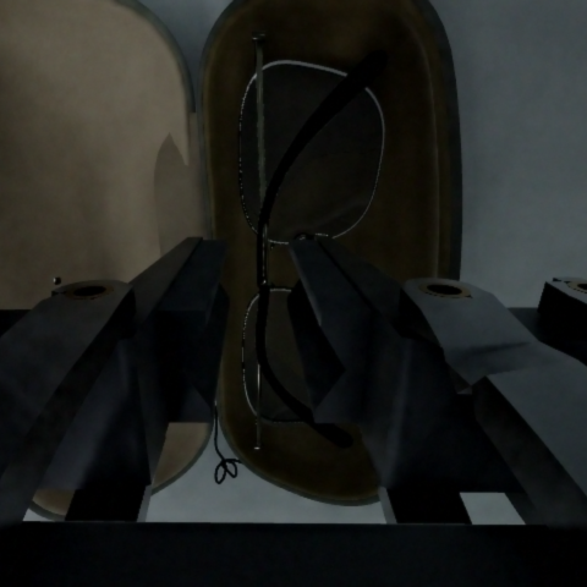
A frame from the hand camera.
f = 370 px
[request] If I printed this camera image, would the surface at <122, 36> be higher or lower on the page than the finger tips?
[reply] higher
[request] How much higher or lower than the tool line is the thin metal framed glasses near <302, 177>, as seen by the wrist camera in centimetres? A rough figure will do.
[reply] up: 3 centimeters
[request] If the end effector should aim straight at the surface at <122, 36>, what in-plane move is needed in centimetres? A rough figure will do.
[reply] left: 4 centimeters, up: 7 centimeters
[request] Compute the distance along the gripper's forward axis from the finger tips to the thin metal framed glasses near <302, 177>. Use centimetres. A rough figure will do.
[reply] around 3 centimeters
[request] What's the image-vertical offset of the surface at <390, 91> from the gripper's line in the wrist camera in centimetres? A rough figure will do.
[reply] up: 5 centimeters
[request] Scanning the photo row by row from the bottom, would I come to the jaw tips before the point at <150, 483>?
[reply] no
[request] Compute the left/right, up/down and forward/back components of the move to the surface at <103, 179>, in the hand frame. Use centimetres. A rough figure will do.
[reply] left: 6 centimeters, up: 3 centimeters, forward: 4 centimeters
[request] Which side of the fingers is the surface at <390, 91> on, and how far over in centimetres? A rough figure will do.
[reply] right: 4 centimeters
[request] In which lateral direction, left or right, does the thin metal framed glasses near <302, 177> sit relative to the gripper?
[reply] right
